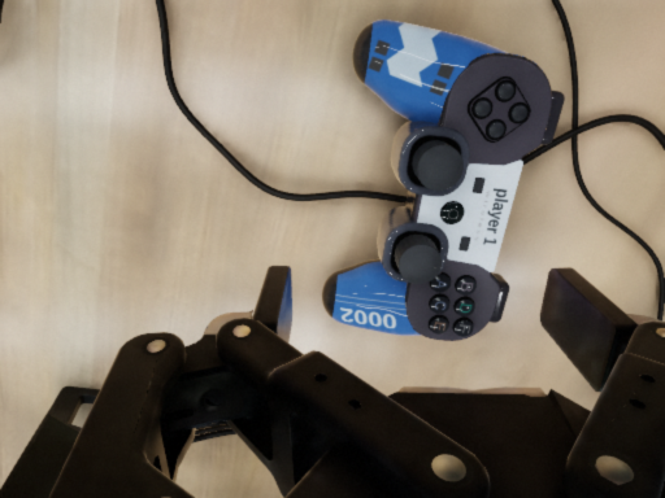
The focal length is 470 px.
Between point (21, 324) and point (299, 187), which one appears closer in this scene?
point (299, 187)

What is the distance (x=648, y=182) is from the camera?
0.251 metres

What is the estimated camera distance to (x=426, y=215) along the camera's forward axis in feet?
0.700

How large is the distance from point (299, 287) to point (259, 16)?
0.142 metres

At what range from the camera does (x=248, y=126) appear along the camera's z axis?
0.779ft

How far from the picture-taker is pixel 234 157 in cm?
23.8

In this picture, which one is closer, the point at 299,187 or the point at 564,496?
the point at 564,496

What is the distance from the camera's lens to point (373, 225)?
10.15 inches

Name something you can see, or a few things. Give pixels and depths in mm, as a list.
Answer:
- black cable [330,195]: 241 mm

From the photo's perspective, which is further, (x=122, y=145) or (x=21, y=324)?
(x=21, y=324)

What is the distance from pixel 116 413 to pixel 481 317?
187mm

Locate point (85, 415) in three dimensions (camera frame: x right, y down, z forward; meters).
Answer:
(-0.161, 0.108, 0.303)

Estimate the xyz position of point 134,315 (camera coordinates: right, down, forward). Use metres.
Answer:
(-0.117, 0.040, 0.277)

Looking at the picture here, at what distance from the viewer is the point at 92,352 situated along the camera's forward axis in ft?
0.937

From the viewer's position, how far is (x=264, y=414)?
4.55 inches

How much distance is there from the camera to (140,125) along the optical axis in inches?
9.31

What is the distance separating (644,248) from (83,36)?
12.27 inches

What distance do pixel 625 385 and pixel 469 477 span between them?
40mm
